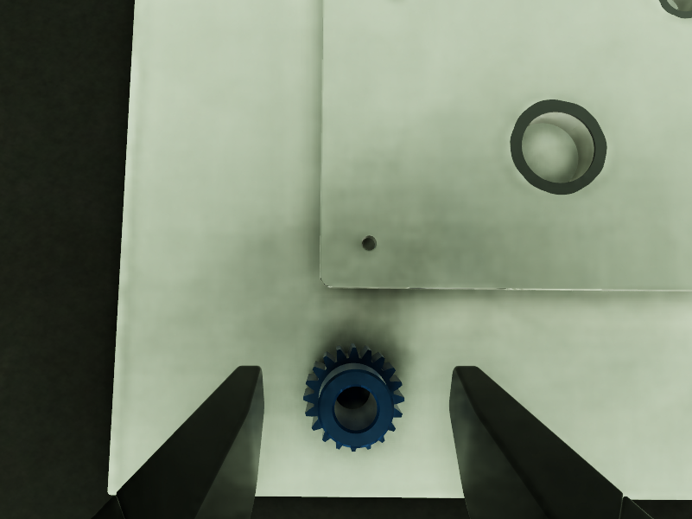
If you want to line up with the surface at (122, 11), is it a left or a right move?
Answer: Left
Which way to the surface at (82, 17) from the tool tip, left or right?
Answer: Left
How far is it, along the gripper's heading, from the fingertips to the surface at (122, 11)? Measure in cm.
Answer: 7.7 centimeters
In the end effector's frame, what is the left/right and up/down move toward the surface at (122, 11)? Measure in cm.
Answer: Left by 6.1 centimeters, up by 6.2 centimeters
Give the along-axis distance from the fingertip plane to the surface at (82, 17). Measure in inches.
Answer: 3.0 inches
